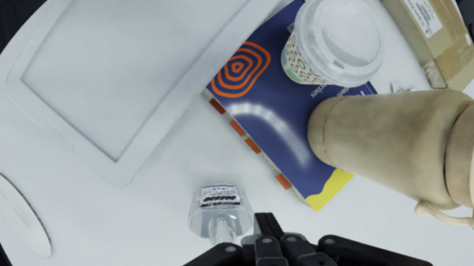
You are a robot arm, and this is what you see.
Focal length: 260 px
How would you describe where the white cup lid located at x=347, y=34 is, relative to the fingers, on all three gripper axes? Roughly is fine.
Right: 3 inches, up: 6 inches, forward: 2 inches.

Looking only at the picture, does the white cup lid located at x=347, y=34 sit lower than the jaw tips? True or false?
False.

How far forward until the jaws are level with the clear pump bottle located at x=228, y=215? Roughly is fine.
4 inches.

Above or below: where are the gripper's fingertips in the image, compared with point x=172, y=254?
Above.

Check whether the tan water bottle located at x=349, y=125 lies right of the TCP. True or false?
True.

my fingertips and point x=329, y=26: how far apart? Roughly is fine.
7 inches.

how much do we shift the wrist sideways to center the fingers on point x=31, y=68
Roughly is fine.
Left: 9 inches.

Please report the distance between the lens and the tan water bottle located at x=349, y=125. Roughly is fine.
9 inches.

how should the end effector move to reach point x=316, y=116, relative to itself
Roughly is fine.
Right: 4 inches, up: 3 inches, forward: 6 inches.

